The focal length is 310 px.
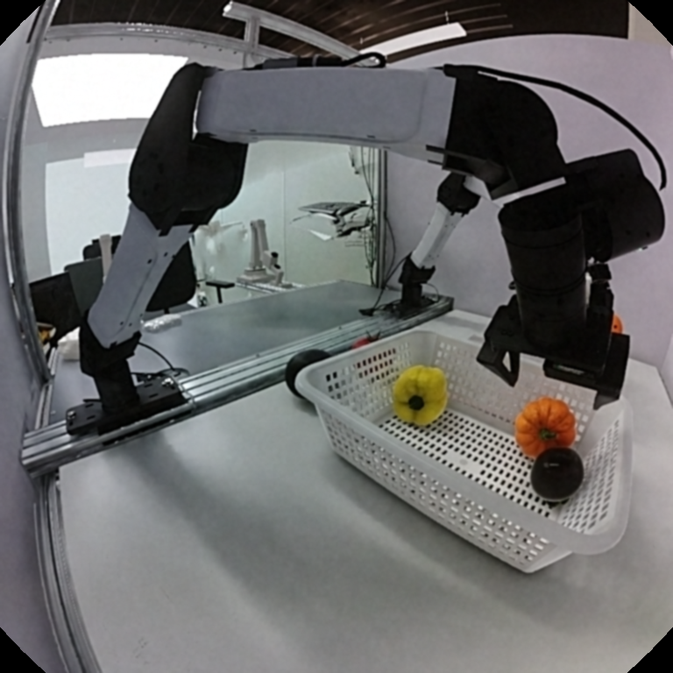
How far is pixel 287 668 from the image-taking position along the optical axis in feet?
0.403

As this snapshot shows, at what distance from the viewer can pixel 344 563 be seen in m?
0.218

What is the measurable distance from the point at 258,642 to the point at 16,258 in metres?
0.713

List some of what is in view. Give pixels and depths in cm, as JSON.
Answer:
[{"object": "dark round produce", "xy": [554, 468], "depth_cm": 23.4}, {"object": "yellow bell pepper", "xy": [422, 399], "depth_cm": 38.5}, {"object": "orange pumpkin", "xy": [545, 431], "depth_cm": 28.4}, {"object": "white plastic basket", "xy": [603, 536], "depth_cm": 11.0}]

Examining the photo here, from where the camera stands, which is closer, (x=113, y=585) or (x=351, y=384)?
(x=113, y=585)

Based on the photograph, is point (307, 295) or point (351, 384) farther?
point (307, 295)

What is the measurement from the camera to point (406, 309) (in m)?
0.850

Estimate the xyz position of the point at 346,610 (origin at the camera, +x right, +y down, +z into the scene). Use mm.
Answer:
(8, 216, 174)

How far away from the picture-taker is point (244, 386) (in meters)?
0.505

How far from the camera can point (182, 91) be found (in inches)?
6.06

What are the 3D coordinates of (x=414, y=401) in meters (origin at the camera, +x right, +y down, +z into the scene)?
(0.102, 0.086, 0.389)

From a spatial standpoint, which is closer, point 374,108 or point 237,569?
point 374,108

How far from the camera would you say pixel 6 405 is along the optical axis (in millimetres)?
245

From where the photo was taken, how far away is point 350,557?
0.224 meters

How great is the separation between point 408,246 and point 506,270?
1.256 feet

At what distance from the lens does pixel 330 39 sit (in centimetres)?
67.9

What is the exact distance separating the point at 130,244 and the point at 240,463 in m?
0.275

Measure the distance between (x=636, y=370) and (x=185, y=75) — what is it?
99.7cm
